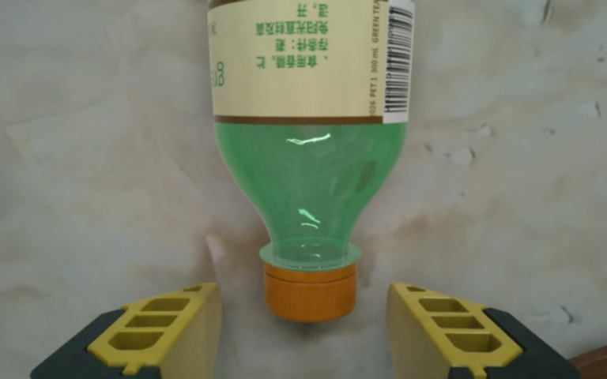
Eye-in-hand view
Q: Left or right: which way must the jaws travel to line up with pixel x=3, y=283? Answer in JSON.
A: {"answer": "left"}
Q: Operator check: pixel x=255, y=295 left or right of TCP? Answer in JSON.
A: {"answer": "left"}
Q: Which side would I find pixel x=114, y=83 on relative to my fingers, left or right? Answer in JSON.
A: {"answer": "left"}
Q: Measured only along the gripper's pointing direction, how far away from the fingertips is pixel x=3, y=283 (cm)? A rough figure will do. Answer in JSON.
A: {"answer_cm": 2}
